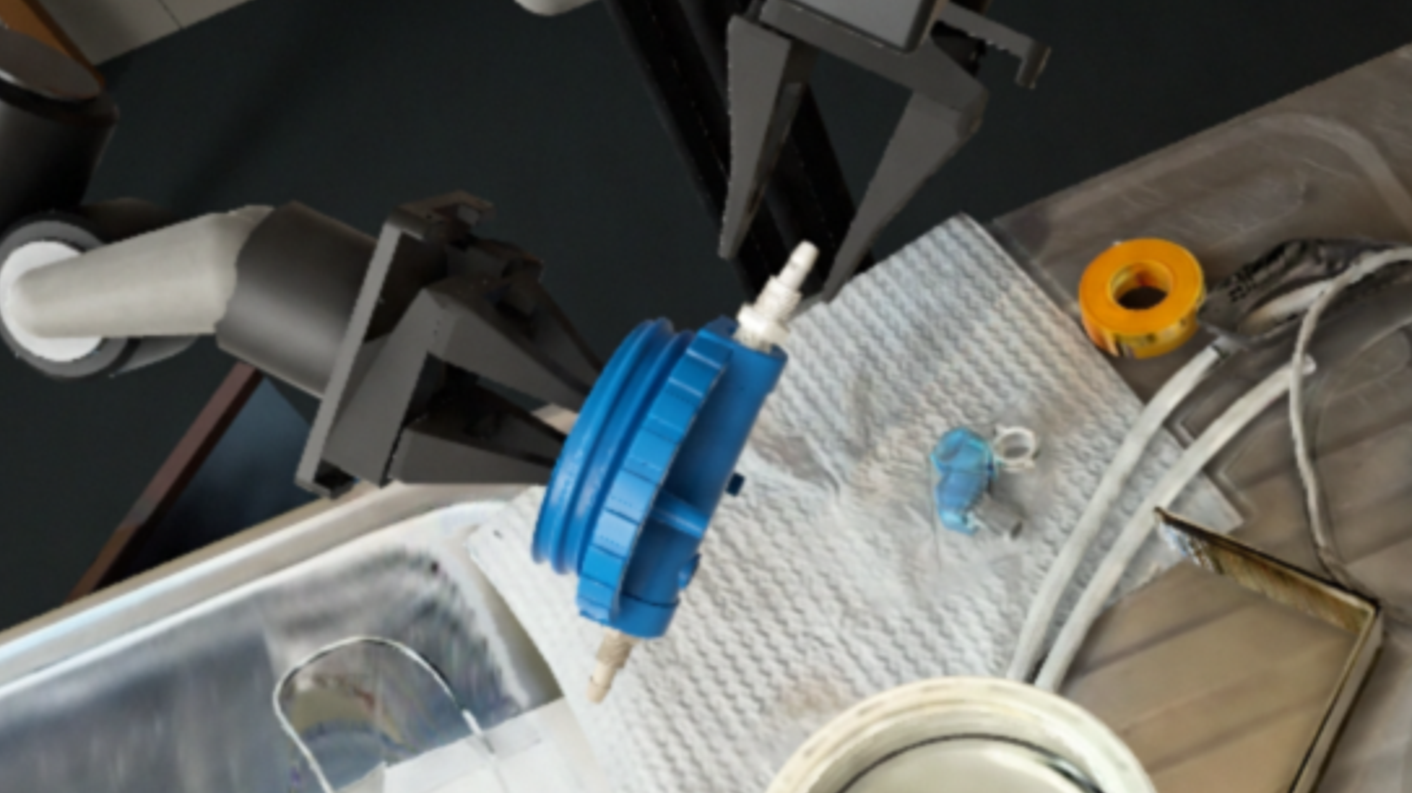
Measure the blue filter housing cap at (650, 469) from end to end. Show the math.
Actual size ≈ 10.9 cm
Edges: (579, 613), (727, 317)
Size in pixels = sqrt((727 - 579)^2 + (613 - 317)^2) = 331 px
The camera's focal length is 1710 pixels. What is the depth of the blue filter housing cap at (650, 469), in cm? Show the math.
Distance = focal length * actual size / size in pixels = 1710 * 10.9 / 331 = 56.3 cm
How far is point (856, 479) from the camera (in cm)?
72.3
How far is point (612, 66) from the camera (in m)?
2.317
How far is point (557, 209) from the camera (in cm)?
219.4
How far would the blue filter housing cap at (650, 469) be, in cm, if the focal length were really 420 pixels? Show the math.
Distance = focal length * actual size / size in pixels = 420 * 10.9 / 331 = 13.8 cm
